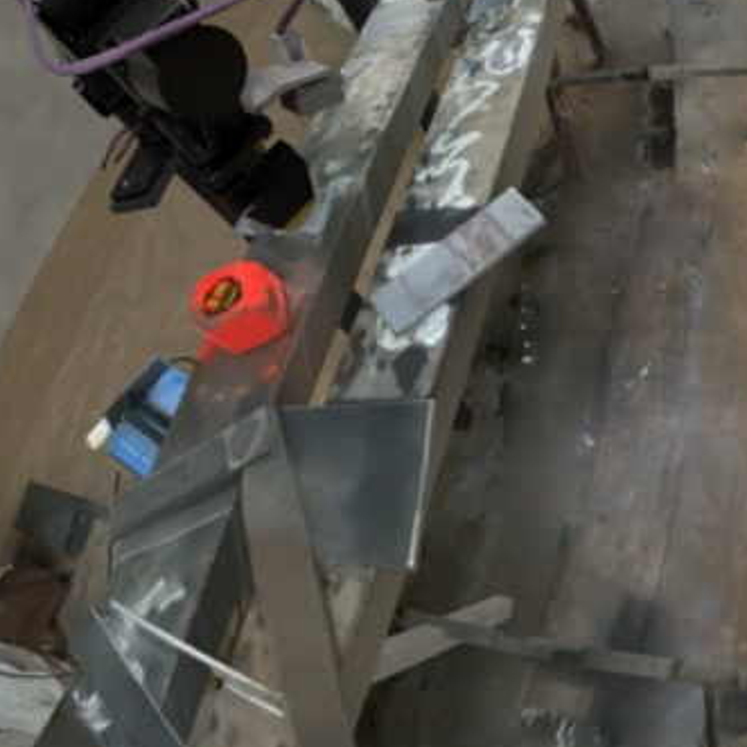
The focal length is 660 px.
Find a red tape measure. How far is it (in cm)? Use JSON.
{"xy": [235, 312], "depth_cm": 45.1}
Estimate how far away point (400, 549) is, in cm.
33.8
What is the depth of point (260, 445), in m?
0.40
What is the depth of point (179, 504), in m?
0.42
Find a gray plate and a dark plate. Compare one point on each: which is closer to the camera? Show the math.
Gray plate: pixel (497, 240), depth ≈ 42.3 cm
Dark plate: pixel (387, 468), depth ≈ 36.9 cm
Compare the depths: 36.9 < 42.3
Answer: dark plate
